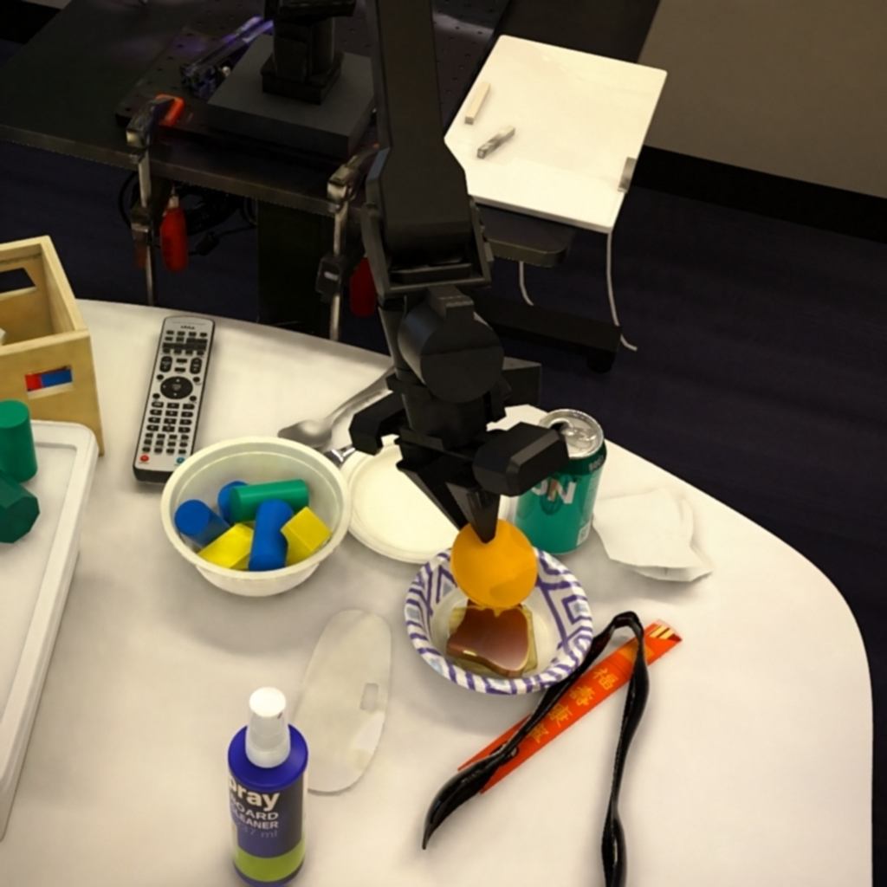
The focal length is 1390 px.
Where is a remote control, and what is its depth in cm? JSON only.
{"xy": [179, 375], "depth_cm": 127.7}
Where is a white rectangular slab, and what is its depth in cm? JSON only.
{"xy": [568, 146], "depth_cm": 135.5}
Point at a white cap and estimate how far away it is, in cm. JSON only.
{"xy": [265, 722], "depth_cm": 83.3}
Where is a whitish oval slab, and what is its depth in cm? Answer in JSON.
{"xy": [320, 717], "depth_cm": 105.7}
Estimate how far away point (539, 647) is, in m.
1.119
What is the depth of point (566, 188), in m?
1.305
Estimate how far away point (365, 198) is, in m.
1.283
